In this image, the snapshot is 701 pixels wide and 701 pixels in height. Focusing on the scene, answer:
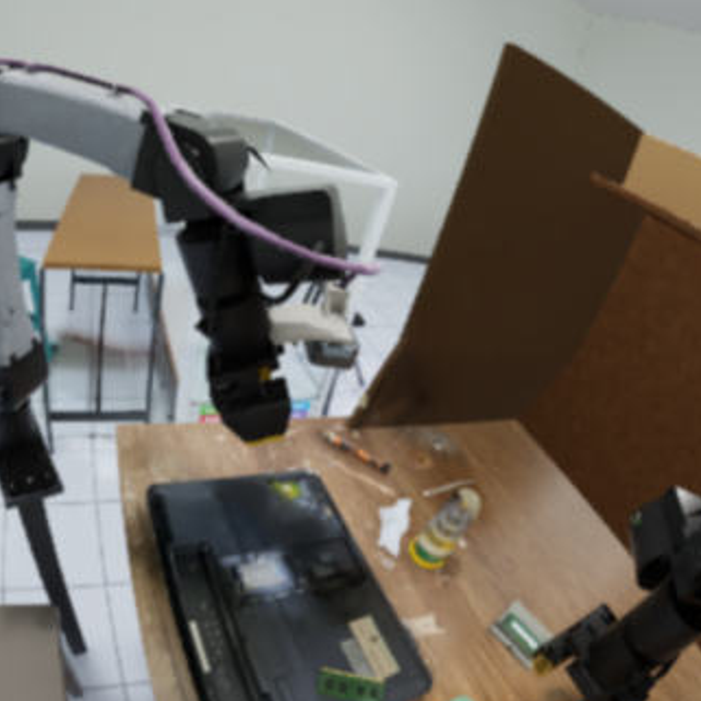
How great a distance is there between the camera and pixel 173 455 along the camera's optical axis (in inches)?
23.97

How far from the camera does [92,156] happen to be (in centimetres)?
30.0

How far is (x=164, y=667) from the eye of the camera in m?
0.364

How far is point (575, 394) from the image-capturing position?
0.841 metres

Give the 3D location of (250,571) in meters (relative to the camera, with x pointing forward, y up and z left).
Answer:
(0.475, -0.244, 0.108)

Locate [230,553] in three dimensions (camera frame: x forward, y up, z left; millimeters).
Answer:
(477, -225, 130)

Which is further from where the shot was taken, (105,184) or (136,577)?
(105,184)

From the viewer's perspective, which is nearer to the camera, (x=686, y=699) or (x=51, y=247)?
(x=686, y=699)

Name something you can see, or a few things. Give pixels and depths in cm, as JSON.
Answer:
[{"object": "wooden-top table", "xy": [99, 241], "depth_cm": 121.0}]

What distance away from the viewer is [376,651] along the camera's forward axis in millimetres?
424

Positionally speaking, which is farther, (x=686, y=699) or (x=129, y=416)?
(x=129, y=416)

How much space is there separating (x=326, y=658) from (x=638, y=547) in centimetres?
31.1

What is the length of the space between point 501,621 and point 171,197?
1.976 feet

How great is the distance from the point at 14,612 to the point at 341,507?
57.7 cm

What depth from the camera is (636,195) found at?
542mm

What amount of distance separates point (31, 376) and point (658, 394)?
36.15 inches

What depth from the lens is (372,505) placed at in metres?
0.648

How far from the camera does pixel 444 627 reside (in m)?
0.502
